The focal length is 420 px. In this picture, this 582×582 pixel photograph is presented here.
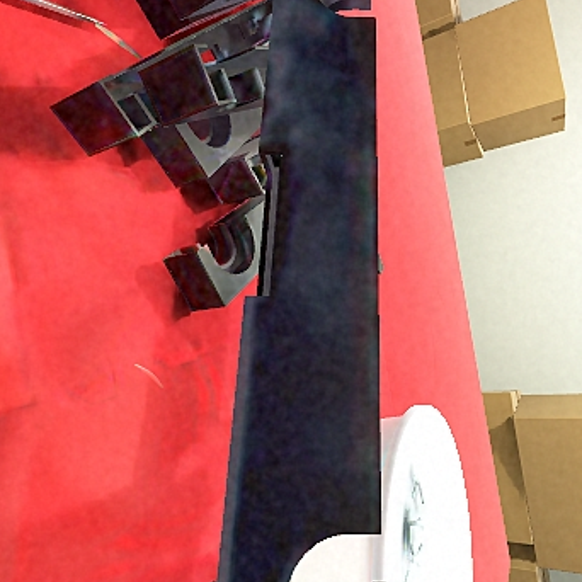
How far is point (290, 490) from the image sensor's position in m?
0.08

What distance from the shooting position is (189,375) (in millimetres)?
206

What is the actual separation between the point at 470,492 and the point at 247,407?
640 mm

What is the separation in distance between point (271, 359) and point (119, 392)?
0.11m

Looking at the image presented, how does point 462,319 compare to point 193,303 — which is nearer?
point 193,303

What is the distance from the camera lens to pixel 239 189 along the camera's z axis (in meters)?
0.22

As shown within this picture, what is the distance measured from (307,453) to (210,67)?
0.560ft

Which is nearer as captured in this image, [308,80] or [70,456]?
[308,80]

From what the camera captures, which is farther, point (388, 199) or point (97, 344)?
point (388, 199)

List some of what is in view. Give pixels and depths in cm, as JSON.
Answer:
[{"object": "black housing", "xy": [312, 188], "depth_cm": 9.7}, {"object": "piled housing", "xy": [240, 80], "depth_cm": 18.0}]

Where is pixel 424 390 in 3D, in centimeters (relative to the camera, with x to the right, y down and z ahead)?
(15.9, 11.6, 49.1)

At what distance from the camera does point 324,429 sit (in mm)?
84

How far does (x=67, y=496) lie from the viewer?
15.8 cm

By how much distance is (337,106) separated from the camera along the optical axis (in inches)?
4.00

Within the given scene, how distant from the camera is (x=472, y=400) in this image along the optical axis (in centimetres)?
69.9

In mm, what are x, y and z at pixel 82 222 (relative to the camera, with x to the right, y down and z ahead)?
(-79, -27, 170)

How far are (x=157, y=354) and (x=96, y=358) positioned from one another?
27 mm

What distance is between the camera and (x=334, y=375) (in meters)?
0.09
